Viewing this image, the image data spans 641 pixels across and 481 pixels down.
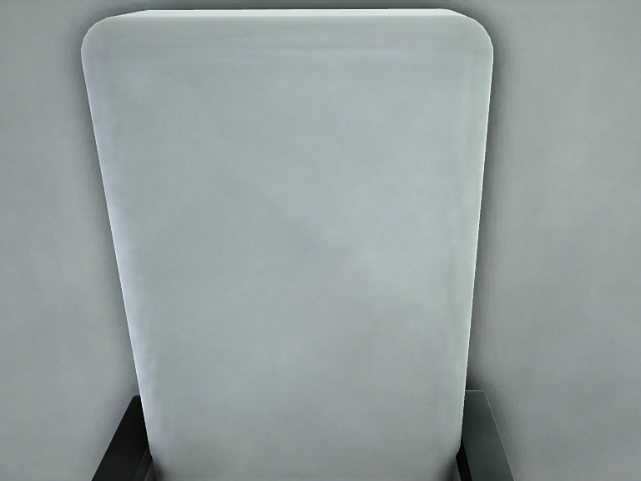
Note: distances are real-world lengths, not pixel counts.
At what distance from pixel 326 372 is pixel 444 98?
0.113 feet

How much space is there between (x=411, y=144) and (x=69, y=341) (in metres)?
0.063

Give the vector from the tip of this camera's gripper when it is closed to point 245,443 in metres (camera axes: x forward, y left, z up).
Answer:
(-0.021, 0.008, 0.006)

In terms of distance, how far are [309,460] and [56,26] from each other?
0.063 metres

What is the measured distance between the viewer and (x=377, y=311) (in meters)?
0.070

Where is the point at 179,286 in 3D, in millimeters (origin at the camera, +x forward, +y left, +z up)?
(70, 16, -5)

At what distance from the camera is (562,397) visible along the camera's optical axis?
0.095 meters

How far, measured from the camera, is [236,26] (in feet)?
0.196

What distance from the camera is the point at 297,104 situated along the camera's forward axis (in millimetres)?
61

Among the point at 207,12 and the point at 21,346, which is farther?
the point at 21,346

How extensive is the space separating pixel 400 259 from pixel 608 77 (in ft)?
0.120

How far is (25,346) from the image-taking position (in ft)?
0.315

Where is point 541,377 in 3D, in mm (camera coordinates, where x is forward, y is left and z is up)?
(94, -34, -21)

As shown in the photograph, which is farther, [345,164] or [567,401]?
[567,401]

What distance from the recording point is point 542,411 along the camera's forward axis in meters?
0.097

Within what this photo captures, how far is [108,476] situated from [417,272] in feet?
0.154

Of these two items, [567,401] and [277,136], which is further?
[567,401]

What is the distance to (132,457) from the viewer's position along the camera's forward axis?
82 millimetres

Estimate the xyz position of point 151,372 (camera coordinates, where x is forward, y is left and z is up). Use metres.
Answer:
(0.075, 0.020, -0.016)

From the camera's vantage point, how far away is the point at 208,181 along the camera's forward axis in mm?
65

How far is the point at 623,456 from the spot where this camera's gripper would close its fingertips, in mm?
52

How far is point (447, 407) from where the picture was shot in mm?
75

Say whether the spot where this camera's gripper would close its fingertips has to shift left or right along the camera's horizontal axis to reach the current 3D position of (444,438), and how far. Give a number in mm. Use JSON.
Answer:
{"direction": "right", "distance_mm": 17}
